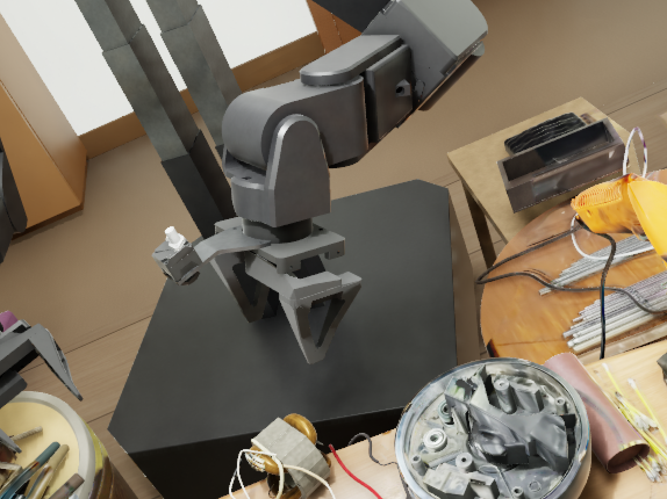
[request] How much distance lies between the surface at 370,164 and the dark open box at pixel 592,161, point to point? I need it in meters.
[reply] 1.17 m.
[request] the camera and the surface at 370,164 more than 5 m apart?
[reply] No.
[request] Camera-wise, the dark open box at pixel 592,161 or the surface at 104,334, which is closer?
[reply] The dark open box at pixel 592,161.
